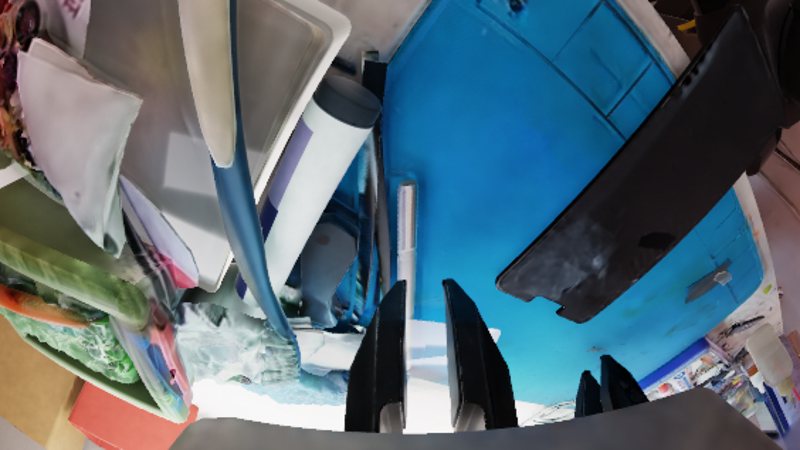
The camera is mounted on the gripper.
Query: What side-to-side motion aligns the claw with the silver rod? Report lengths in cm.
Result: Left: 0.5 centimetres
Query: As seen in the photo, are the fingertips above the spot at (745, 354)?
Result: Yes
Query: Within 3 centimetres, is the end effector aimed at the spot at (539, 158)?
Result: No
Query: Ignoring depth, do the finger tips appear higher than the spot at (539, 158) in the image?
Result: No
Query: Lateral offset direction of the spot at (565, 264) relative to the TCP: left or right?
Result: Right
